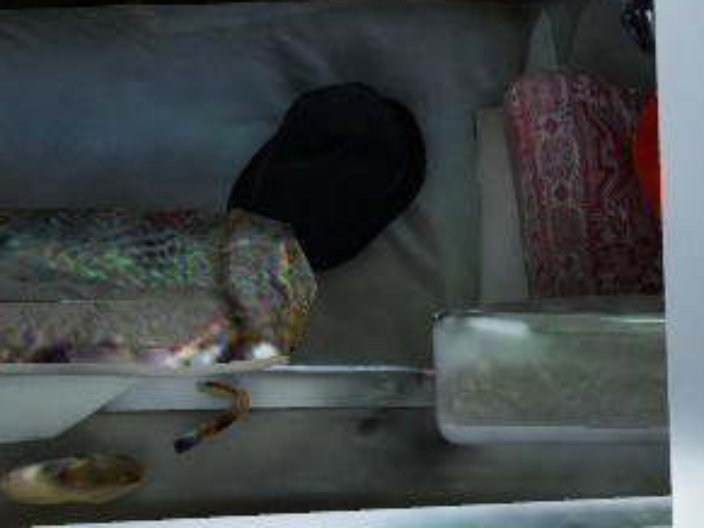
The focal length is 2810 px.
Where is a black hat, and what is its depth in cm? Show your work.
Location: (366, 158)
Endpoints: (278, 130), (395, 217)
Size in the image = sqrt((395 - 278)^2 + (217 - 130)^2) = 146 px
Physical size ≈ 18.5 cm
Distance = focal length * physical size / size in the image = 2810 * 18.5 / 146 = 356.1 cm
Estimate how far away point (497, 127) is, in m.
3.449
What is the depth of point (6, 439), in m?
2.857
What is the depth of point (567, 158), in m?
3.269
